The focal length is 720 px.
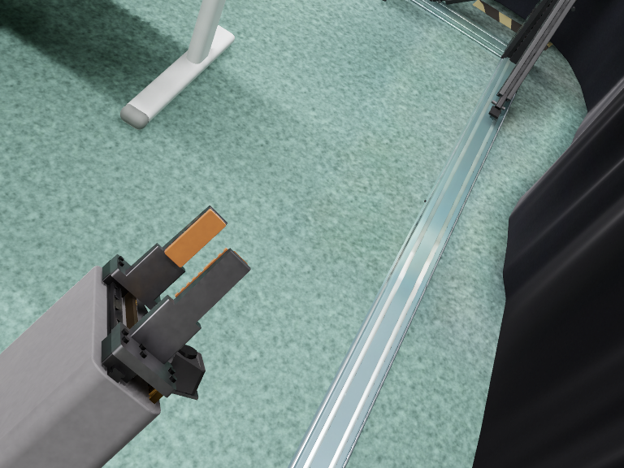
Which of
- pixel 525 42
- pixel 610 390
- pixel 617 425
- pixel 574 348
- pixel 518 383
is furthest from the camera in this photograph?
pixel 525 42

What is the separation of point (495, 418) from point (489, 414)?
0.03 metres

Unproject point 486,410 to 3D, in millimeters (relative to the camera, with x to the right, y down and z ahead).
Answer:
(352, 357, 1459)

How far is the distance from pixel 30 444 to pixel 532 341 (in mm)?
1209

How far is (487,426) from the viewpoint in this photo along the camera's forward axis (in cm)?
142.0

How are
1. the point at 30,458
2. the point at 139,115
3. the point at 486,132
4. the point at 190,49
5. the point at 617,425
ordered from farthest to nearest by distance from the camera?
the point at 486,132, the point at 190,49, the point at 139,115, the point at 617,425, the point at 30,458

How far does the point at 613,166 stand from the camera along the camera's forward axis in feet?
4.75

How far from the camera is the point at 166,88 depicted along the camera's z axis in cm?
162.9

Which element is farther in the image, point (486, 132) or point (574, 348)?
point (486, 132)

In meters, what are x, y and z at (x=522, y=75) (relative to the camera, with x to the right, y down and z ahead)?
(0.590, -0.446, 2.031)

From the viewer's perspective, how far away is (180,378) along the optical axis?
1.362ft

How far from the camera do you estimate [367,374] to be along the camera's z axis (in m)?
1.40

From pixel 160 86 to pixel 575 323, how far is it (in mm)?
1007

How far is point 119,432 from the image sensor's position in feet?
1.15

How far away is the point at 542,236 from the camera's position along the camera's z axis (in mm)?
1603

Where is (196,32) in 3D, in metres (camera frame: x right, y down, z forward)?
(-0.263, -0.459, 1.645)

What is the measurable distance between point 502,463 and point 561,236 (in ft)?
1.68

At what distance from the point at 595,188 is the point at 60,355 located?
4.285 ft

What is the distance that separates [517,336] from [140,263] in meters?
1.19

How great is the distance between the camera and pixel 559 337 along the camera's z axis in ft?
4.31

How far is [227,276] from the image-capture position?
368 mm

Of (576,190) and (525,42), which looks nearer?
(576,190)

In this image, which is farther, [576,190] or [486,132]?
[486,132]
